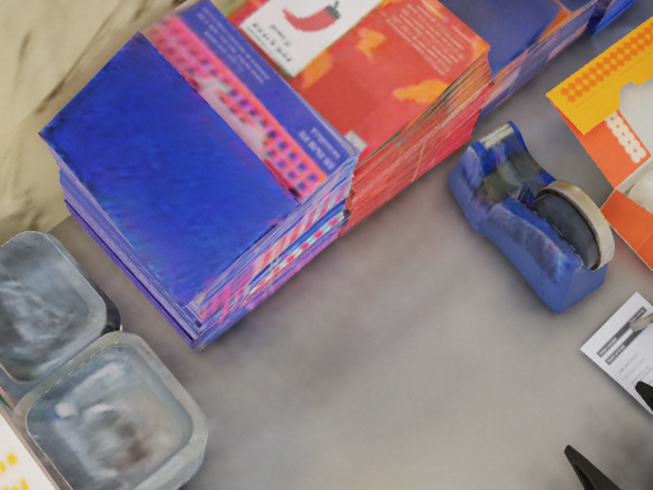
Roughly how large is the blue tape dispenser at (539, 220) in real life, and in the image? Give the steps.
True span ≈ 17.6 cm
Edges: (468, 146), (601, 285)
Apparent span = √((601 - 468)² + (285 - 146)²) = 192 px
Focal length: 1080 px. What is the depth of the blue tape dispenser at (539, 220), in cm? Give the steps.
Distance from the camera = focal length × true span / apparent span = 1080 × 17.6 / 192 = 99.0 cm
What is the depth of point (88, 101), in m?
0.797
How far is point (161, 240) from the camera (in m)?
0.782
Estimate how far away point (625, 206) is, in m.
0.980
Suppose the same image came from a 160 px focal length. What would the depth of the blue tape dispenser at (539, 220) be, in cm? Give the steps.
Distance from the camera = focal length × true span / apparent span = 160 × 17.6 / 192 = 14.7 cm
